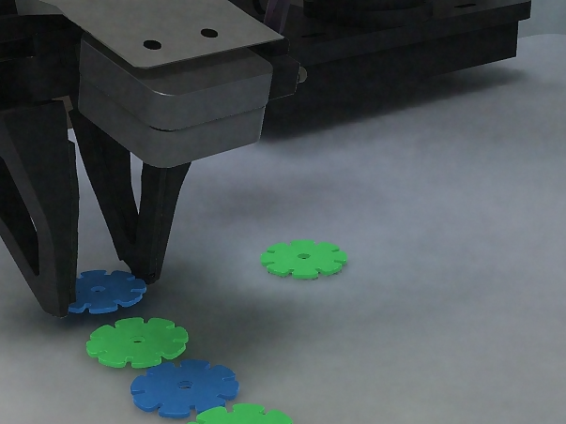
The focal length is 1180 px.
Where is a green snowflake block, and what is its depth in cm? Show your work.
Pixel: (152, 344)
Endpoints: (87, 342), (187, 342)
Size in pixels = 187 - 87 = 100 px
Physical size ~ 3.3 cm
Distance = focal length * physical size / size in pixels = 1180 * 3.3 / 100 = 38.9 cm
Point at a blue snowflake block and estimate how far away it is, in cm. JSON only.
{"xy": [112, 290], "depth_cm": 41.5}
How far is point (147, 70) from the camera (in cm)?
31.5
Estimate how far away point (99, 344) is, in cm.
38.6
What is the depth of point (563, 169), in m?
0.553
